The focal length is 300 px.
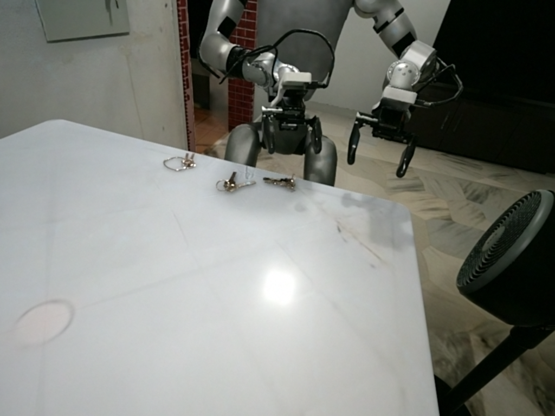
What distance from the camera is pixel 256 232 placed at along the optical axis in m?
0.442

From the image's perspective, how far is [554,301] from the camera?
44.4 centimetres

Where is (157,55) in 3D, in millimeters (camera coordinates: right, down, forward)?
(-458, -583, 1128)

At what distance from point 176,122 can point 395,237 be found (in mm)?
1201

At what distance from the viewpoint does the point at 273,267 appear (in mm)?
390

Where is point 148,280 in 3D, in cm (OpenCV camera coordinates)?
(-15.4, 8.6, 35.2)

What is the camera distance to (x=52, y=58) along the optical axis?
29.37 inches

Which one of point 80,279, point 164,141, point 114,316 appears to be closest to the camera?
point 114,316

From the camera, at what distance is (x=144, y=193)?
48.7 cm

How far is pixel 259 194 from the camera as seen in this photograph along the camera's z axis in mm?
521

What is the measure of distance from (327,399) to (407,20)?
717mm

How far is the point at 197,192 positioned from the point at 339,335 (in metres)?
0.321

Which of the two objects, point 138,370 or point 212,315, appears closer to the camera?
point 138,370

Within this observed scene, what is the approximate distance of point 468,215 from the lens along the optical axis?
1894 mm

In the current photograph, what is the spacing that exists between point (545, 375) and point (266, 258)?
4.449 feet

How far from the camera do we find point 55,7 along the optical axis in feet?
2.354

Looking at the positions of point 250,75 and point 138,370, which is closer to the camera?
point 138,370
